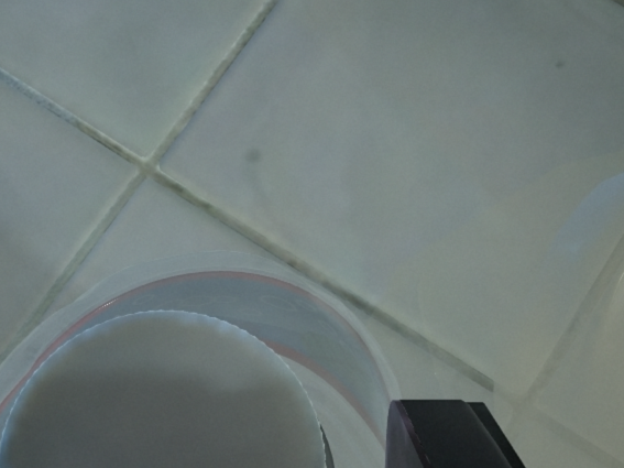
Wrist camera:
camera range to pixel (438,224) ... 12.8 in
which nearer pixel (128,404) vs pixel (354,85) ... pixel (128,404)
3D dist pixel (128,404) to pixel (39,263) ... 8.6 in
